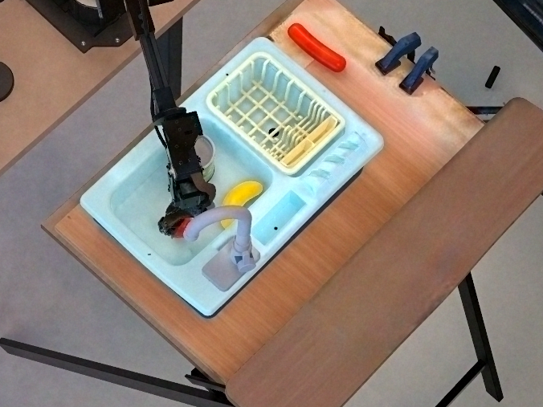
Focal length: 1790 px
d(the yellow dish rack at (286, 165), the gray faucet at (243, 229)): 0.2 metres
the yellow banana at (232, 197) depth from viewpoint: 2.6 metres
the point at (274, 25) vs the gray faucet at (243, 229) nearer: the gray faucet at (243, 229)
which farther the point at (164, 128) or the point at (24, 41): the point at (24, 41)
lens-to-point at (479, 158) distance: 2.6 metres
